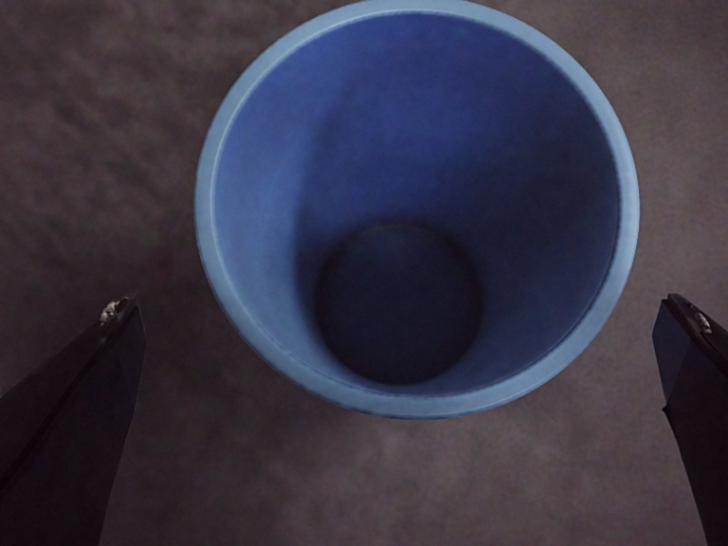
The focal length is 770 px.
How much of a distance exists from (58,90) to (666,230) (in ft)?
0.703

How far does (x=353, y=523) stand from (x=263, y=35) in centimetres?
16.9

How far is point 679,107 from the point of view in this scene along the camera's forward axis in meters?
0.268

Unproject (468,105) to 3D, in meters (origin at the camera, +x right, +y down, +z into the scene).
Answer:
(0.025, -0.040, 0.185)

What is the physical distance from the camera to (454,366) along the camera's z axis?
239 mm

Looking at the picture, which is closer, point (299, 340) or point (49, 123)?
point (299, 340)

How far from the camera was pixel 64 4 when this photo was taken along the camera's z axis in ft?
0.918

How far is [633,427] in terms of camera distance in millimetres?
243

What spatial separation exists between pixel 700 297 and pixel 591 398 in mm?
50

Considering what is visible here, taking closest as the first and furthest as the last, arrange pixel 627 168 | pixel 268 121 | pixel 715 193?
pixel 627 168, pixel 268 121, pixel 715 193

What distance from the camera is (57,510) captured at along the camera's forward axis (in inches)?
4.16

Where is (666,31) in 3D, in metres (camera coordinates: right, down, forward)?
(0.107, -0.085, 0.274)

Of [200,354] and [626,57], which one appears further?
[626,57]

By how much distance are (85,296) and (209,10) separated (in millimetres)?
111

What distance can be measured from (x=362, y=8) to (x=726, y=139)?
16.5cm

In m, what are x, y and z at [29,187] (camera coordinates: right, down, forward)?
(-0.114, -0.029, 0.264)

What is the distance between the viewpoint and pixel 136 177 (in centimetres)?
26.4

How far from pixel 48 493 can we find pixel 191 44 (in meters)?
0.206

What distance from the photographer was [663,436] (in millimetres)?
242

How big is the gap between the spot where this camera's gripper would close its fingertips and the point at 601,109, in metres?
0.057

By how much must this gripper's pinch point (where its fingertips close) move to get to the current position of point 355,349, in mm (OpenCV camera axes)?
(-9, 16, 106)

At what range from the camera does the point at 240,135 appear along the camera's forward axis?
0.159 meters

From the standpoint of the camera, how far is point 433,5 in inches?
6.13

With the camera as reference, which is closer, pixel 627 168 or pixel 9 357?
pixel 627 168

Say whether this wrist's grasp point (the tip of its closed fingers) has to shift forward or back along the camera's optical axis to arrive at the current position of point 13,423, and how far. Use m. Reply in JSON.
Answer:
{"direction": "back", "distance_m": 0.036}

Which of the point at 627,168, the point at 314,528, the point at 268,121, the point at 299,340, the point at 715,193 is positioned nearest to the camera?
the point at 627,168

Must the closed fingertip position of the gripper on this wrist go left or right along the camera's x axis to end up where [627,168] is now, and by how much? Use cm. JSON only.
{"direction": "right", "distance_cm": 4.4}
